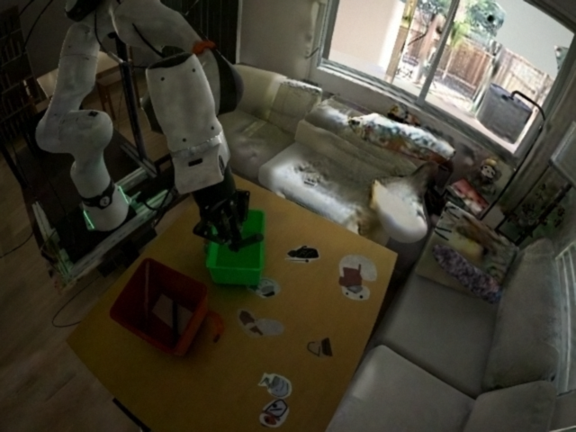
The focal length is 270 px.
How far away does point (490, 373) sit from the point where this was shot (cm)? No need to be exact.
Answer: Approximately 80cm
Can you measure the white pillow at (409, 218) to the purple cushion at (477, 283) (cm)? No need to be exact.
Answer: Approximately 48cm
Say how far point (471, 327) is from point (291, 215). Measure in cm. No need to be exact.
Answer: Approximately 110cm
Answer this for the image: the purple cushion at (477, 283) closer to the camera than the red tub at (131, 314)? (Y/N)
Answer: N
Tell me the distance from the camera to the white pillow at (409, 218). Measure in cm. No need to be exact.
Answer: Approximately 119cm
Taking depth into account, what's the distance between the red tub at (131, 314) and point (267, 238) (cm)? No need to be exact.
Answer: Approximately 33cm
